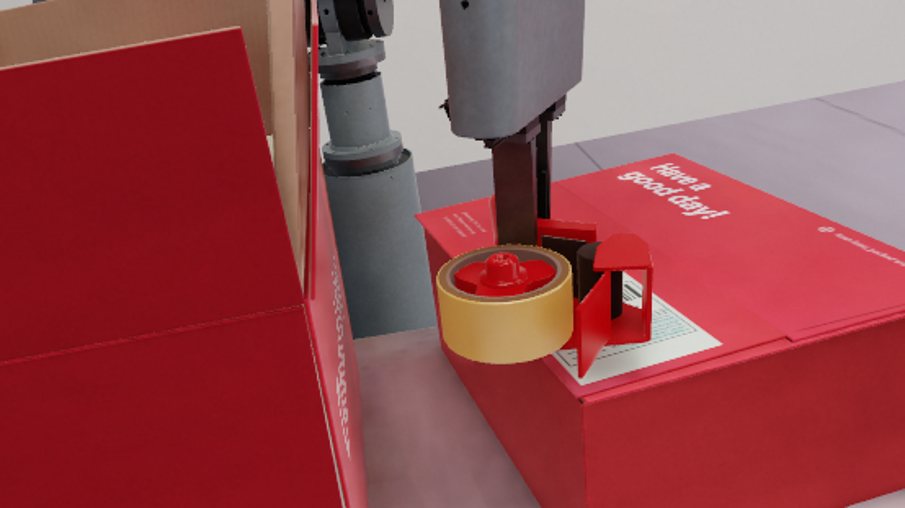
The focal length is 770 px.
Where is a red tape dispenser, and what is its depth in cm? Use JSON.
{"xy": [544, 306], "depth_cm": 48.1}
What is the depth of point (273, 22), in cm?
36.5
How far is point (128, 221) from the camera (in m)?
0.40
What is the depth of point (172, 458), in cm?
47.5
